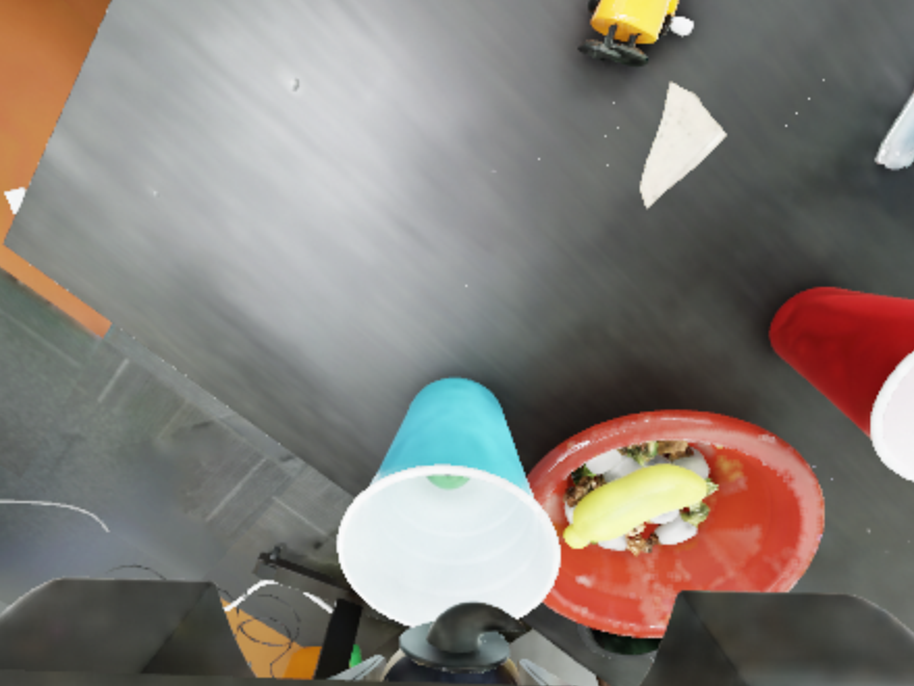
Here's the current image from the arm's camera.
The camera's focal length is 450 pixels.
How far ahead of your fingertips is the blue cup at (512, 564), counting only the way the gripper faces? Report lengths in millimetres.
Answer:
83 mm
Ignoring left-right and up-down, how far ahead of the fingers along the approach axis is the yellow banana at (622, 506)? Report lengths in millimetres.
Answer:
136 mm
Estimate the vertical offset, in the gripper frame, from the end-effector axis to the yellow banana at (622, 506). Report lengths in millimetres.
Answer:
down 31 mm
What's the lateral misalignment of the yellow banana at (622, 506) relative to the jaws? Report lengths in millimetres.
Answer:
right 102 mm
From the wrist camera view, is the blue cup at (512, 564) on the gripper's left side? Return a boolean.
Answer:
false
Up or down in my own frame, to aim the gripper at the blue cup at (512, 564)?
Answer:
down
